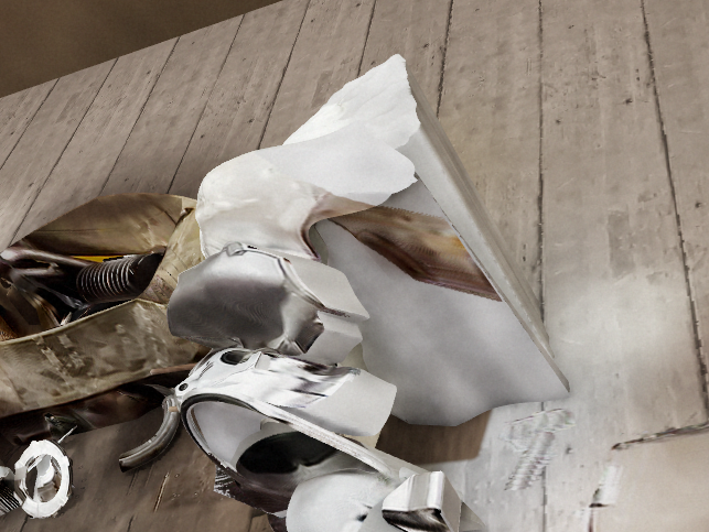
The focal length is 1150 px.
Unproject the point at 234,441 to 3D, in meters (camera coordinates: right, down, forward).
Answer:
(-0.125, 0.182, 1.187)

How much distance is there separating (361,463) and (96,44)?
1.893 m

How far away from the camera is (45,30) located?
2740mm

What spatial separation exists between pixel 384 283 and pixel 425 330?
7.8 cm

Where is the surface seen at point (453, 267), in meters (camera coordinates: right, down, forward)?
(0.103, 0.001, 1.185)

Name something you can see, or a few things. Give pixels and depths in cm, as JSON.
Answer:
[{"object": "curved grey metal bar", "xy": [144, 451], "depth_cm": 146.9}, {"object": "white crumpled sheet", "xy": [315, 175], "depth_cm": 113.9}]

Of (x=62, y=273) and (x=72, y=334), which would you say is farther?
(x=62, y=273)

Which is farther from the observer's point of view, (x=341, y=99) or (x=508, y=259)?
(x=508, y=259)

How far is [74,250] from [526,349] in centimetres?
78.6

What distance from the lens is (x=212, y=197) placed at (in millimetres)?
1159

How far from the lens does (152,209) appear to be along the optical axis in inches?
65.19

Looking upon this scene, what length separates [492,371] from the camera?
4.160ft

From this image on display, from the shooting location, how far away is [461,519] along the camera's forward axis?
1.105 m

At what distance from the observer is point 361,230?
115.8cm

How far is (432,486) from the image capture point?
1.063 metres

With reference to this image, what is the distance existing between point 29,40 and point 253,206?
1818 millimetres

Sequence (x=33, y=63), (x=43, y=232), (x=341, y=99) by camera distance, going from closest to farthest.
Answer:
1. (x=341, y=99)
2. (x=43, y=232)
3. (x=33, y=63)

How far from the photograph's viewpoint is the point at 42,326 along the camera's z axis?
175.0 cm
